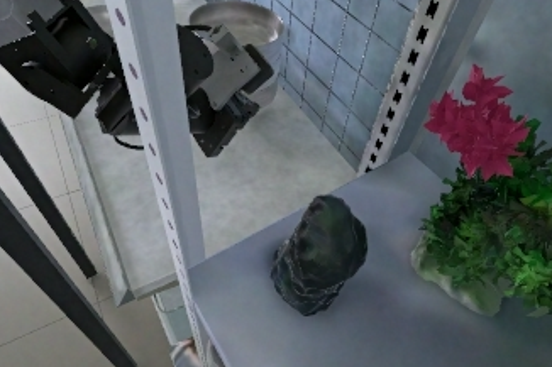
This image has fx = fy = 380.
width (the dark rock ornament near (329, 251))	4.9 centimetres
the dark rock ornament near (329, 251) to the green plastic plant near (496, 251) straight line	12.7 centimetres
